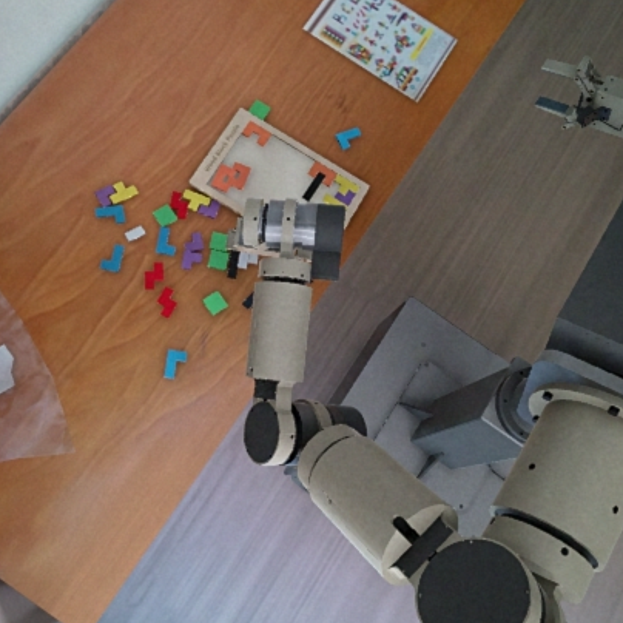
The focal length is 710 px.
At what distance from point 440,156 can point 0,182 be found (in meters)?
1.41

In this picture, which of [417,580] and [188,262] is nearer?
[417,580]

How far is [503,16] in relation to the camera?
1.46 metres

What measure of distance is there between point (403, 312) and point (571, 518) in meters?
1.06

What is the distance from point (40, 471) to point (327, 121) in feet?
2.54

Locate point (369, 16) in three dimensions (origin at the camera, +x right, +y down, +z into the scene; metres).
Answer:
(0.108, -0.556, 1.389)

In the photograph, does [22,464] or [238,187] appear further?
[238,187]

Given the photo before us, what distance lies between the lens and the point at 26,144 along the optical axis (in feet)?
3.85

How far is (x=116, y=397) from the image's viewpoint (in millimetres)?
1087

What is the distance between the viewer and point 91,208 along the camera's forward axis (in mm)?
1166

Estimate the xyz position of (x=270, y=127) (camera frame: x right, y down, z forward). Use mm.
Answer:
(-73, -322, 1272)

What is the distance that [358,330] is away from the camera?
199.0 centimetres

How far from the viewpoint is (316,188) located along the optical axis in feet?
4.11

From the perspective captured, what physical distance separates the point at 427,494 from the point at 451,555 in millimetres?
65

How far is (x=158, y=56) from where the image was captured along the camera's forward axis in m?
1.27

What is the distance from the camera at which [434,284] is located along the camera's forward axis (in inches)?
81.92

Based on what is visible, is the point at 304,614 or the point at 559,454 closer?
the point at 559,454
